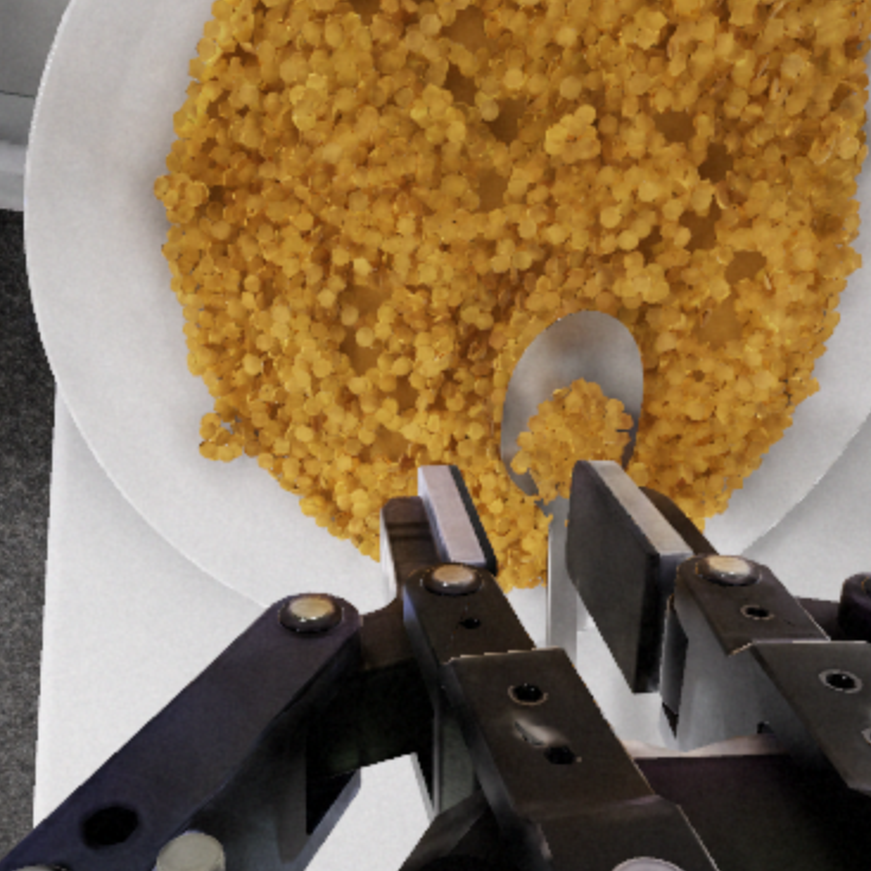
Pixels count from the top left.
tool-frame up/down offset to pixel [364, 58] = up: 7.3 centimetres
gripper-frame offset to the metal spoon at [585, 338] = right: 2.6 centimetres, up: 1.7 centimetres, forward: 5.2 centimetres
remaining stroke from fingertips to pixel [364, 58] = 5.4 centimetres
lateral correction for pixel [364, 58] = left
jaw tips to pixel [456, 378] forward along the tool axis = 5.5 centimetres
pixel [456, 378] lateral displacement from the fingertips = left: 0.1 centimetres
